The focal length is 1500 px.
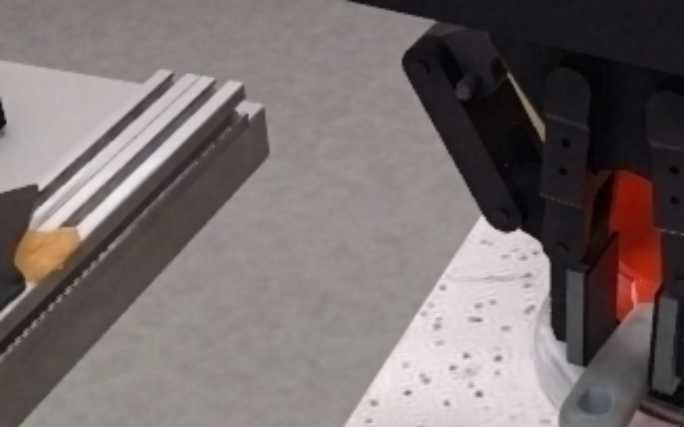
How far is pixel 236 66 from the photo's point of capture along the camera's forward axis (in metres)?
2.04

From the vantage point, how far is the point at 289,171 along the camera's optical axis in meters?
1.80

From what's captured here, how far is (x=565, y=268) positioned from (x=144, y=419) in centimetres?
106.6

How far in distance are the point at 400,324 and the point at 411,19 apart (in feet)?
2.31

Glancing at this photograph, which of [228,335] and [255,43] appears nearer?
[228,335]

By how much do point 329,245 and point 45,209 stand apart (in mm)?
1150

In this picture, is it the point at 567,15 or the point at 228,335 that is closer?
the point at 567,15

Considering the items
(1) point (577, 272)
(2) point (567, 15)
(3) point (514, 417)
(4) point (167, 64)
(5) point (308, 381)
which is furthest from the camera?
(4) point (167, 64)

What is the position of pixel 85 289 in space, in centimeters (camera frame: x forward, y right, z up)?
(50.7, -8.6, -2.6)

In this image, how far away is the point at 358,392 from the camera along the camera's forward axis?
144.9cm

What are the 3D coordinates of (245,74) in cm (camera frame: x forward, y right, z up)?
(201.9, -12.9, 18.5)

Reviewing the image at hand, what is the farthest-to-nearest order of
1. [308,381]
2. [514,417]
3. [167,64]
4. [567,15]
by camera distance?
[167,64] → [308,381] → [514,417] → [567,15]

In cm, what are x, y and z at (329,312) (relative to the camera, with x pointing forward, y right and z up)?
(156.1, -1.3, -10.3)

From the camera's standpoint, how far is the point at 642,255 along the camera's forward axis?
0.52 metres

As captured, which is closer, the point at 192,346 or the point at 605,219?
the point at 605,219

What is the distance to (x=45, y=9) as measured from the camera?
223.8 cm

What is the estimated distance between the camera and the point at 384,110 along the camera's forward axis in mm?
1910

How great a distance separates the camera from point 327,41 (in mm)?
2085

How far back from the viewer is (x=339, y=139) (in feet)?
6.09

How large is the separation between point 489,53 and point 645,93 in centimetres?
4.6

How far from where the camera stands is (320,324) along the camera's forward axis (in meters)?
1.54

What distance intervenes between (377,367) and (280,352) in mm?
102

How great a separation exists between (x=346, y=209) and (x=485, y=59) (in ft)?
4.36
